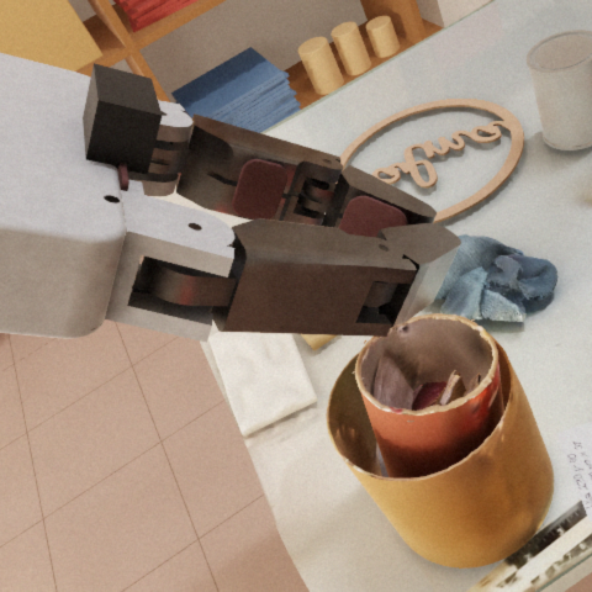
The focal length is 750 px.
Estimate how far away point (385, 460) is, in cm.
43.4
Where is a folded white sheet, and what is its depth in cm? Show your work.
Pixel: (258, 395)
Edge pixels: (224, 386), (300, 356)
Span in pixels = √((300 − 224)² + (386 − 356)²) = 82 px
Real span ≈ 6.7 cm
Distance = focal length × real span ÷ span in pixels = 750 × 6.7 ÷ 82 = 61.3 cm
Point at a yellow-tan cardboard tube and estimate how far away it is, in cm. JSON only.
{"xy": [511, 464], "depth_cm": 40.3}
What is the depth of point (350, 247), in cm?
30.0
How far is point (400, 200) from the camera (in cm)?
37.2
